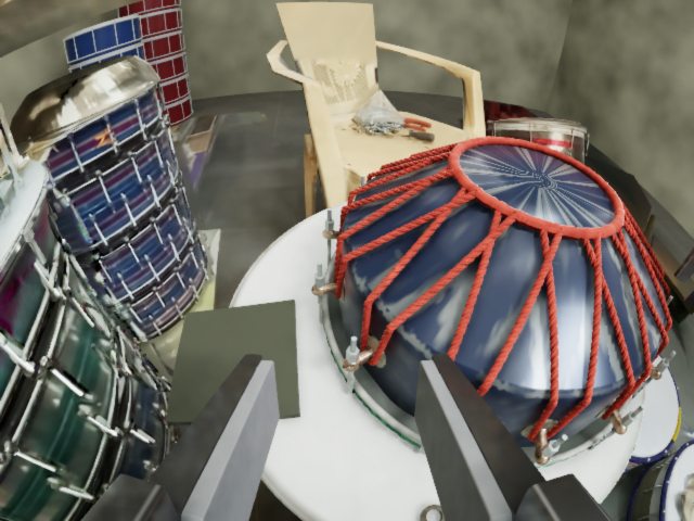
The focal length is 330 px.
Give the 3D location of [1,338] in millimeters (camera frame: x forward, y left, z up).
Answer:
(152, 275, -62)

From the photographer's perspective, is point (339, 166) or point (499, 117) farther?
point (499, 117)

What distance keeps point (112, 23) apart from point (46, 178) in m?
1.52

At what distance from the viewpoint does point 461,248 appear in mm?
235

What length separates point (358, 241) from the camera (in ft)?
0.96

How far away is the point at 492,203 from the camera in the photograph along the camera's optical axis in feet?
0.74

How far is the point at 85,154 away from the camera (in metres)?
0.45

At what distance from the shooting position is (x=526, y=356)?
0.627 ft

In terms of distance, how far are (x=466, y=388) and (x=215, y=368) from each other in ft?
1.01

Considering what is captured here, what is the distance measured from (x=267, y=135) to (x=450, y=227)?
72.05 inches

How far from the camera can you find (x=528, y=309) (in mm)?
193

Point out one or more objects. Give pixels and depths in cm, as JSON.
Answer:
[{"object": "metal bowl", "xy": [56, 109], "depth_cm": 40.0}, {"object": "blue drum", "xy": [544, 331], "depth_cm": 19.4}]

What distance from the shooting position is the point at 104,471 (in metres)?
0.29

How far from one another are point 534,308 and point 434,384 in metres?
0.18

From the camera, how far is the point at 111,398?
0.33 metres

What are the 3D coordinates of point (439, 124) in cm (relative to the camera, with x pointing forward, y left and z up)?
(99.3, -30.6, 44.9)

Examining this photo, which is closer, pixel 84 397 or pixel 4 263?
pixel 4 263

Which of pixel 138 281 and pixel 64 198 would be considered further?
pixel 138 281
